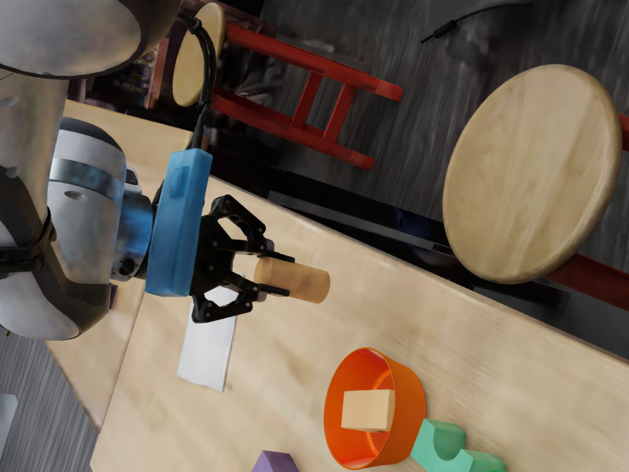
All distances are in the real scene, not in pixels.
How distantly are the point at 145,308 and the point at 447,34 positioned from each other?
1.583 metres

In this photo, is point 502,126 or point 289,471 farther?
point 502,126

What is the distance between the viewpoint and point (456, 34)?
8.676 ft

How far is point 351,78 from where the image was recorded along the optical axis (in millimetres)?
2733

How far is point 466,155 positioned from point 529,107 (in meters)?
0.140

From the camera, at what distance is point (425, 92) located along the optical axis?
8.883 ft

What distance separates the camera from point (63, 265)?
601 mm

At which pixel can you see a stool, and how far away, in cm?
(301, 134), 273.4 cm

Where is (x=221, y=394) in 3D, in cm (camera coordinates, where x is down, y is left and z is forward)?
(22.6, 13.3, 118.5)

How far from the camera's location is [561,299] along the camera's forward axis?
1971mm

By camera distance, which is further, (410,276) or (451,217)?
(451,217)

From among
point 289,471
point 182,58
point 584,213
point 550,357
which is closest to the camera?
point 550,357

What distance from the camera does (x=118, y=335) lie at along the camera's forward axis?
160.6cm

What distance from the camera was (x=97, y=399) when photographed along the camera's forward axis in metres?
1.618

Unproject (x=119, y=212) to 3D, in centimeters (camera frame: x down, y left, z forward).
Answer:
(-2.0, 16.4, 69.5)

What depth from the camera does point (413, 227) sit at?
71.88 inches

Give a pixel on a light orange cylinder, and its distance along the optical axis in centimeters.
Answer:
(291,278), 89.1 centimeters

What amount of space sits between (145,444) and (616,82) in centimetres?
140.3

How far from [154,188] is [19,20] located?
1.368 m
